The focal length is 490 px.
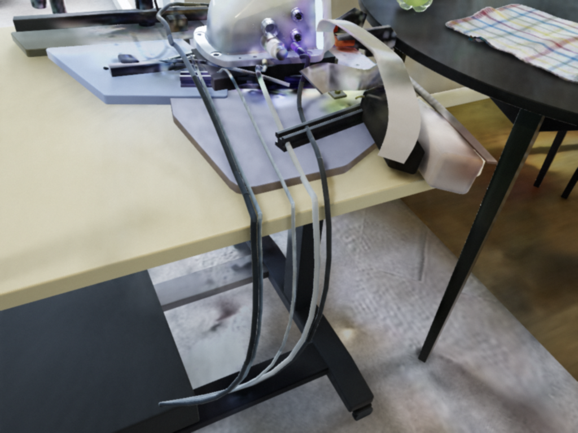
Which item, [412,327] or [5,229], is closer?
[5,229]

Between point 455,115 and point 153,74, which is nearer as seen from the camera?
point 153,74

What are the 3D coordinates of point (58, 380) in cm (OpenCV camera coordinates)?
(-45.5, 32.6, 97.9)

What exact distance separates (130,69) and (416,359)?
3.183ft

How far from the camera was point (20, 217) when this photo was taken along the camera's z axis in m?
0.530

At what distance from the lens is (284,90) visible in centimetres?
74.9

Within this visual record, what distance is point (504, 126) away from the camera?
217.0 centimetres

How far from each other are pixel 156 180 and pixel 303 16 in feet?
1.076

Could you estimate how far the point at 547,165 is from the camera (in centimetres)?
177.8

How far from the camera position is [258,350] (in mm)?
1267

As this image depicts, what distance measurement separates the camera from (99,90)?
2.338ft

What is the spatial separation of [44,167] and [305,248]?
2.032 ft

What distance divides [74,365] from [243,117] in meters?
0.661

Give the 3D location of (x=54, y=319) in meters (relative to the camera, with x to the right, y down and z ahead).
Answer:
(-0.515, 0.227, 1.085)

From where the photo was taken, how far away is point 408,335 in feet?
4.339

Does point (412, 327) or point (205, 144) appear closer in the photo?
point (205, 144)

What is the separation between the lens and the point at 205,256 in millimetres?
1502
